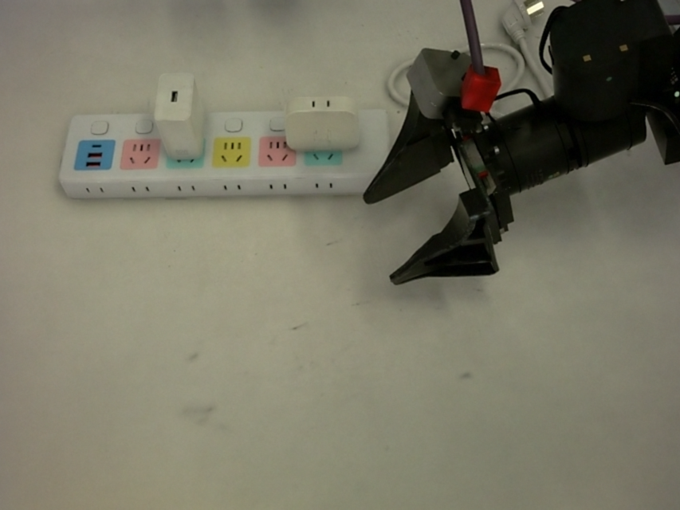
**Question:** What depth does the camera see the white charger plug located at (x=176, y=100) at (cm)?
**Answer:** around 64.4 centimetres

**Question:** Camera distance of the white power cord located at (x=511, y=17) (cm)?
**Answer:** around 77.1 centimetres

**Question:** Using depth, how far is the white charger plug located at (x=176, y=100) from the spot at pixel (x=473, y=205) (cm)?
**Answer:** around 29.7 centimetres

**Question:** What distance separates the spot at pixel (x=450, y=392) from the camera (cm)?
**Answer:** around 59.9 centimetres

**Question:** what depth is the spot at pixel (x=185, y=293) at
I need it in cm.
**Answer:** around 64.8 centimetres

